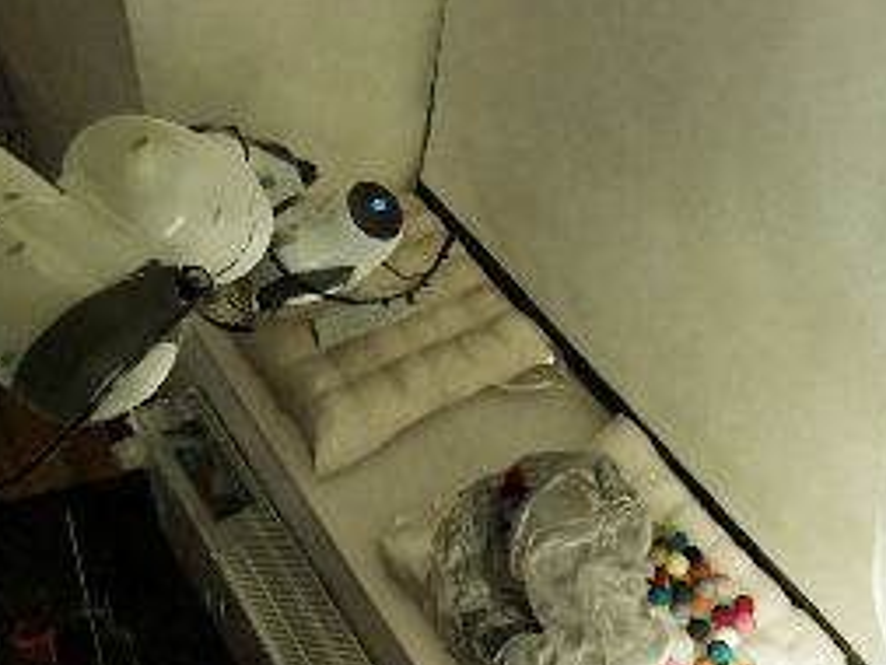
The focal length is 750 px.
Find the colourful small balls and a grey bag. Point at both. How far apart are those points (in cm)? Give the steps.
Colourful small balls: pixel (677, 579), depth ≈ 93.2 cm
Grey bag: pixel (572, 596), depth ≈ 86.3 cm
Offset in the image plane ≈ 13.9 cm
Depth offset = 93.2 - 86.3 = 6.9 cm
Straight-line distance = √(offset in the image plane² + depth offset²) = √(13.9² + 6.9²) = 15.5 cm
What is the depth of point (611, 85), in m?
0.915
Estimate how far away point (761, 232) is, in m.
0.828
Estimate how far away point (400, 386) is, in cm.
107.3
